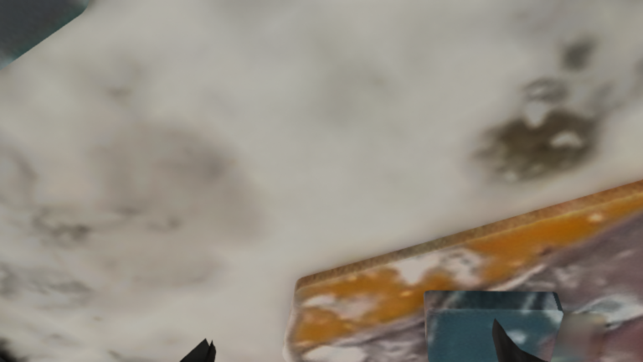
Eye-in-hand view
How far does pixel (583, 289) sit from the gripper fingertips? (in millimeters) 85
Relative to the hand, does pixel (640, 221) fall on the left or right? right
How deep is pixel (612, 240) relative to the fingertips, in the gripper's pointing direction? (in millimeters) 36
For alignment with pixel (612, 240), how should the TCP move sideways and vertically in the tool frame? (in millimeters) right: 73 and up: 8
Estimate how much forward motion is left before the fingertips come level with pixel (640, 221). (in millimeters) 33
Up or down in the image to point at pixel (640, 221)? up
